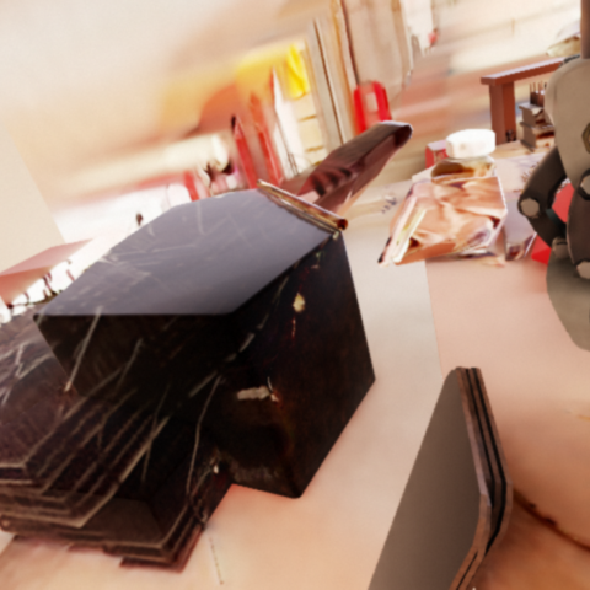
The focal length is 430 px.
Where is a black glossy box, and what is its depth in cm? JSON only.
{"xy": [197, 365], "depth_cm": 81.2}
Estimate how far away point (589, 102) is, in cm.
14.4
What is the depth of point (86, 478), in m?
0.818
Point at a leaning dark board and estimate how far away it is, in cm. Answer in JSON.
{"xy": [436, 551], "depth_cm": 20.0}
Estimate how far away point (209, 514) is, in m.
0.907
